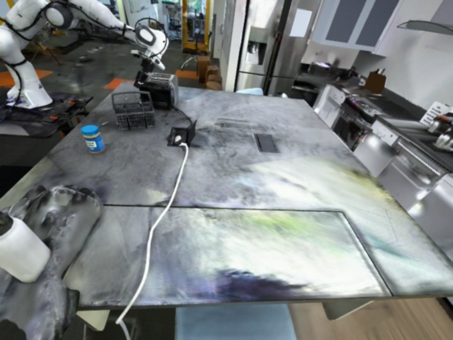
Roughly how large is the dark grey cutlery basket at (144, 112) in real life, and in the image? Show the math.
True size ≈ 22.7 cm
Edge pixels: (131, 90), (136, 129)
Size in the image = sqrt((136 - 131)^2 + (129 - 90)^2) = 39 px
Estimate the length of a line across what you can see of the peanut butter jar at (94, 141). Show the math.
True size ≈ 10.1 cm
Edge pixels: (92, 135), (98, 153)
Size in the image = sqrt((98 - 92)^2 + (153 - 135)^2) = 19 px
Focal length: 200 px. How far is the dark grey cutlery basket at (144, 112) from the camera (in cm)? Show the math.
Depth = focal length * true size / size in the image = 200 * 22.7 / 39 = 116.4 cm
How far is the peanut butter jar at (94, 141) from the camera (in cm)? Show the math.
Depth = focal length * true size / size in the image = 200 * 10.1 / 19 = 106.3 cm
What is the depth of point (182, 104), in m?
1.62
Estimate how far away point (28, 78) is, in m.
1.13
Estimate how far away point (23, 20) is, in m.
0.97
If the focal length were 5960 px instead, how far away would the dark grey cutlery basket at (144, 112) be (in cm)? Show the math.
Depth = focal length * true size / size in the image = 5960 * 22.7 / 39 = 3469.0 cm
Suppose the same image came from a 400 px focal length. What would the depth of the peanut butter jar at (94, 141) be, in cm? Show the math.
Depth = focal length * true size / size in the image = 400 * 10.1 / 19 = 212.6 cm
